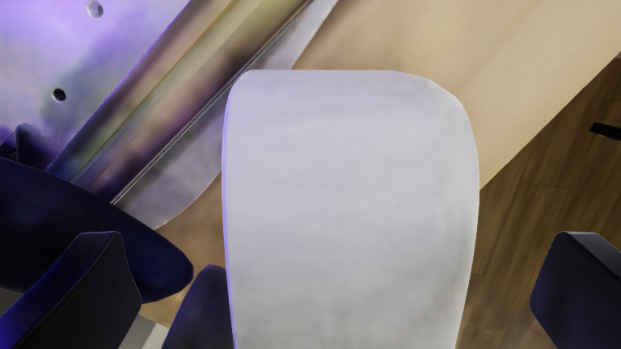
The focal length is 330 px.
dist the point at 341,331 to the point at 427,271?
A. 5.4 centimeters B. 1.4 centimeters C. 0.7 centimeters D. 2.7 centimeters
D.

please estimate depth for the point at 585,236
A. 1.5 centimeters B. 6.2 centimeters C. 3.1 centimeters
B.

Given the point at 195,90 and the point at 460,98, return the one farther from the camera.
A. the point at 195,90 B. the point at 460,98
B.

